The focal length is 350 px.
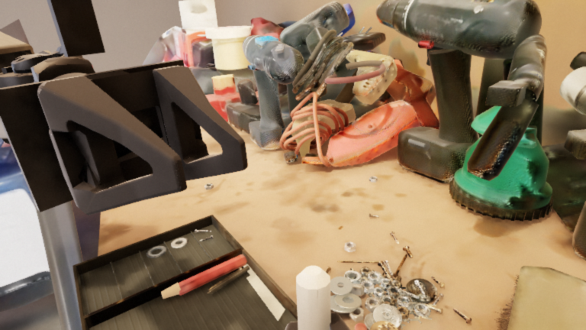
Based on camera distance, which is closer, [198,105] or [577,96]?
[198,105]

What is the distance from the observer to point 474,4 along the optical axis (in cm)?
39.9

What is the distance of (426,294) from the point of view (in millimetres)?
305

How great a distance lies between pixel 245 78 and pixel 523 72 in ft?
2.402

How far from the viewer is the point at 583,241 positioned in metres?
0.337

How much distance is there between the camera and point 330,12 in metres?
0.593

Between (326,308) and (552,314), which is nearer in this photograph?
(326,308)

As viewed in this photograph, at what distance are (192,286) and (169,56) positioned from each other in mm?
939

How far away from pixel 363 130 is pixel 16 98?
468mm

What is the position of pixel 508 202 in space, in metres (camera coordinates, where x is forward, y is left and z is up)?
(0.398, -0.245, -0.043)

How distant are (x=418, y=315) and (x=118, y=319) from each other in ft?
0.836

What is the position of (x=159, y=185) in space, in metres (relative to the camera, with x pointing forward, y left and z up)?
(0.144, 0.055, -0.008)

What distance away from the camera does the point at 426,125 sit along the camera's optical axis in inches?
23.15

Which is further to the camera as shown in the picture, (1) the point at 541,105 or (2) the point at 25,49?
(1) the point at 541,105

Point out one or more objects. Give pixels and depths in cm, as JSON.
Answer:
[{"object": "blue-grey cordless drill", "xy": [266, 50], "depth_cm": 58.7}, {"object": "cream thick ring", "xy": [210, 34], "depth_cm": 86.2}]

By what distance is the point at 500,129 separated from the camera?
0.325m

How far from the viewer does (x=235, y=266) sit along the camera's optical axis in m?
0.347

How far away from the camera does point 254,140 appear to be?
68.6 centimetres
